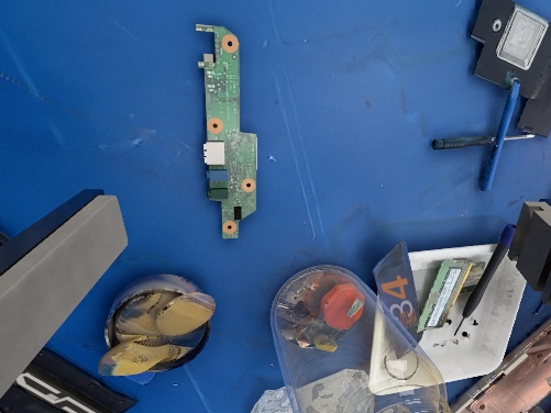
the round shallow container at [151, 338] distance from viewpoint = 242 mm.
less depth (the small green circuit board at [222, 115] vs the clear jar at [334, 365]) = The clear jar.
depth to the spot at pixel [284, 43] = 226 mm.
the round shallow container at [151, 338] distance from the green memory stick at [434, 310] = 209 mm.
the green memory stick at [434, 310] observed depth = 299 mm.
distance from the clear jar at [334, 365] to the small green circuit board at [222, 115] = 144 mm.
